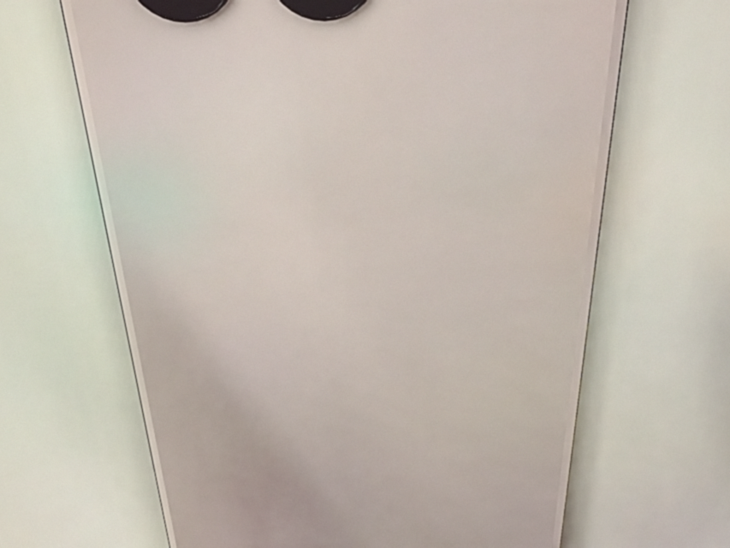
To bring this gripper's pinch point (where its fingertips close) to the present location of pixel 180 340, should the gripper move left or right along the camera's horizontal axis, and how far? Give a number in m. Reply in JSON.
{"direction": "left", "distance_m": 0.030}

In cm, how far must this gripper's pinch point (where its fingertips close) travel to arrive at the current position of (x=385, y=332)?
4.3

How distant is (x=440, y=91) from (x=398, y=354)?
0.043 meters

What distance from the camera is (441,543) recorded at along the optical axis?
14.5cm

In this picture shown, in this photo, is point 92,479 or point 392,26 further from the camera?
point 92,479

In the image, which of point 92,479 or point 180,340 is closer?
point 180,340

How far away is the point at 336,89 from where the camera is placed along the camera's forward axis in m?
0.106

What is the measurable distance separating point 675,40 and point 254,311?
2.94 inches

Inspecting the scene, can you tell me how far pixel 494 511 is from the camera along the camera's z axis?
5.53 inches

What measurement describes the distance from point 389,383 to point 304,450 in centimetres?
2.1

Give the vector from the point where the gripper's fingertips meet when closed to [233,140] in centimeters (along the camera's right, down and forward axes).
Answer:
(-1.9, -2.4, 2.9)

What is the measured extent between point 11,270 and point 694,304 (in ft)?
0.378

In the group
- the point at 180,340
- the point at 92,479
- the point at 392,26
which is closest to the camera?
the point at 392,26

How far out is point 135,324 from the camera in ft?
0.408

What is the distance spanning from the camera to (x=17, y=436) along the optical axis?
0.484 feet

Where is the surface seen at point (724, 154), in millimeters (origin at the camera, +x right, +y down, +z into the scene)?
(55, -18, 117)

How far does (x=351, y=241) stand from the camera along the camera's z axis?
4.58 inches

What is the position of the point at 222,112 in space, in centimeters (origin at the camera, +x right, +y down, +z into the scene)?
(-2.0, -2.2, 10.8)

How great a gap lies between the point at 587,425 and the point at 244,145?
0.267 ft

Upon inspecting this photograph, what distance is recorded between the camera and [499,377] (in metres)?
0.127

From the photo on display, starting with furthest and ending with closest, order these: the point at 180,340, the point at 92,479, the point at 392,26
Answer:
the point at 92,479 → the point at 180,340 → the point at 392,26

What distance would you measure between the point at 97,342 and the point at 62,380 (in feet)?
0.037

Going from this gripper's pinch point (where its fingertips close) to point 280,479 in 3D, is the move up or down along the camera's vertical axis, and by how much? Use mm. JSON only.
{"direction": "down", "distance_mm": 31}

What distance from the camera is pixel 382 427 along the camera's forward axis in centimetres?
13.2

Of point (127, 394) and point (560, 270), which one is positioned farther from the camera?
point (127, 394)

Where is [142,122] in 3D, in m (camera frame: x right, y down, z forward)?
(-0.031, -0.021, 0.109)

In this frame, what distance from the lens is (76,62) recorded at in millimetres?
107
